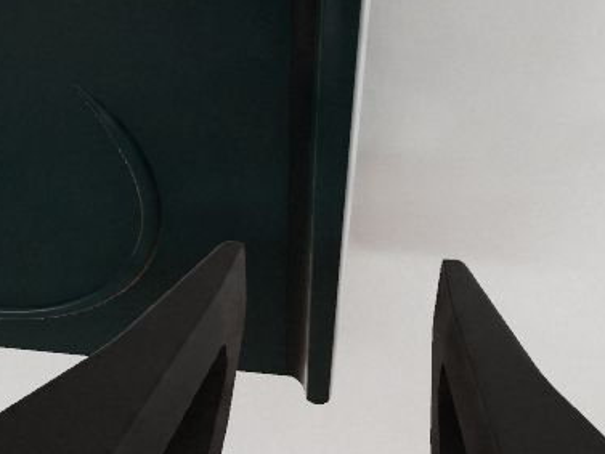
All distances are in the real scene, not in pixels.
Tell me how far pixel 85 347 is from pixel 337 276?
0.229 feet

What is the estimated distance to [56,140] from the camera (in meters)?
0.14

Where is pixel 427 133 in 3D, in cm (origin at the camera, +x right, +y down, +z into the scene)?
(3.6, -2.7, 22.6)

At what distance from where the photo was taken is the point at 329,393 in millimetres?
180

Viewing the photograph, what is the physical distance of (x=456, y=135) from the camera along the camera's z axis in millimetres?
225

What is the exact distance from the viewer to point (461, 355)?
9.1 cm

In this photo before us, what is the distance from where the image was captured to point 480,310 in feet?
0.32

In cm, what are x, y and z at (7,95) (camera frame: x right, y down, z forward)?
(-5.0, -2.2, 13.6)

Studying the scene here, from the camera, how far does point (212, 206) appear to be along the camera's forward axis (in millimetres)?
150

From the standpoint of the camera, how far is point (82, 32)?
124 millimetres

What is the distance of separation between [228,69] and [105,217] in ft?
0.15

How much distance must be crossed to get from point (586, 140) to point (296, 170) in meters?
0.12

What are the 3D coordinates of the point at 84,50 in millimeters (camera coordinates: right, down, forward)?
(-35, -28, 127)

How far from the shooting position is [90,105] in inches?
5.28

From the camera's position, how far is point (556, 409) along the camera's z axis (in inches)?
3.02
